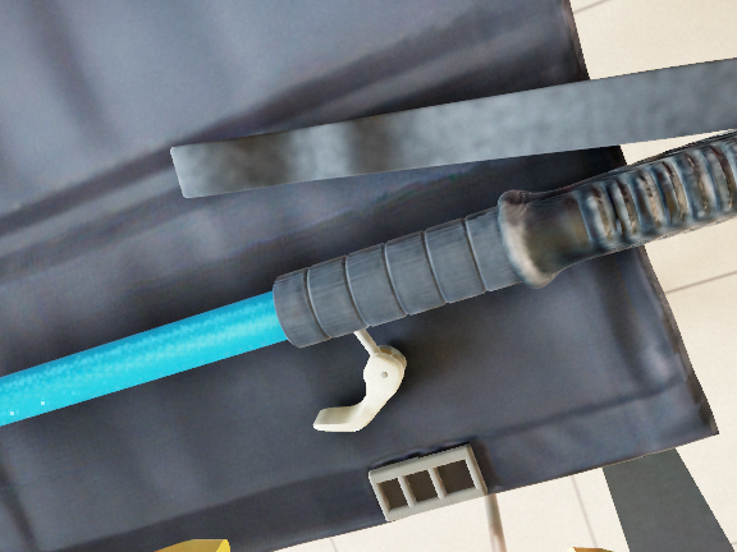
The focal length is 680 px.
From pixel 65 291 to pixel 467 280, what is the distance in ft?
0.498

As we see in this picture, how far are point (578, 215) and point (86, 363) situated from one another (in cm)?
16.9

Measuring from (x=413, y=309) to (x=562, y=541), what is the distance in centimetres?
68.3

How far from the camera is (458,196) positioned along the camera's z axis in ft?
0.740

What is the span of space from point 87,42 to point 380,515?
198 millimetres

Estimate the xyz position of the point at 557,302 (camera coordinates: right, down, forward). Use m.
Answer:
(0.063, 0.009, 0.229)

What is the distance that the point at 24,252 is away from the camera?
256mm

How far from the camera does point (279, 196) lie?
9.28 inches

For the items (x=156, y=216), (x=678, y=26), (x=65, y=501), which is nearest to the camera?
(x=156, y=216)

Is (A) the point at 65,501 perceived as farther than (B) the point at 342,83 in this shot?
Yes

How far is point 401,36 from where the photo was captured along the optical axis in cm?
21.8

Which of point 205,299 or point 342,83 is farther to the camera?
point 205,299

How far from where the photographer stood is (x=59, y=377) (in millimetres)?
237

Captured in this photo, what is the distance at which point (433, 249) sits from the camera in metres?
0.206

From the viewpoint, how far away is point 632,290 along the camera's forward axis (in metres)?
0.223

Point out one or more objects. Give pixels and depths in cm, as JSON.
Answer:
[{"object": "cream lever", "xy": [389, 373], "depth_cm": 22.7}]

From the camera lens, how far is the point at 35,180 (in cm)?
24.9

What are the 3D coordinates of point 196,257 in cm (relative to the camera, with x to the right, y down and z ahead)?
(-6.2, -0.7, 24.6)
